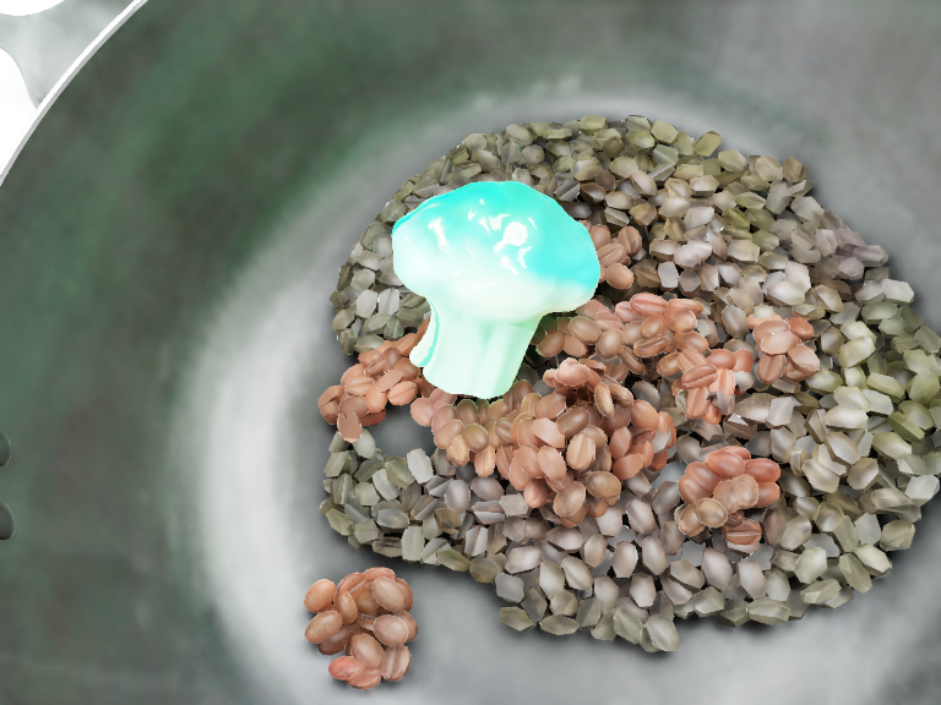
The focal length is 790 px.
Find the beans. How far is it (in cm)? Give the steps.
Pixel: (816, 539)
Edge pixels: (770, 625), (816, 457)
Apparent size = sqrt((816 - 770)^2 + (625 - 457)^2) = 174 px
True size ≈ 4.5 cm
Distance = focal length * true size / apparent size = 790 * 4.5 / 174 = 20.4 cm
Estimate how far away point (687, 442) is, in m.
0.225
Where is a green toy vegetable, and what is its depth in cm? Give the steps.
Pixel: (515, 250)
Edge pixels: (411, 217), (535, 330)
Apparent size = sqrt((535 - 411)^2 + (330 - 217)^2) = 168 px
True size ≈ 4.7 cm
Distance = focal length * true size / apparent size = 790 * 4.7 / 168 = 22.1 cm
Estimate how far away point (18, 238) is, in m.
0.184
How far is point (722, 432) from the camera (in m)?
0.222
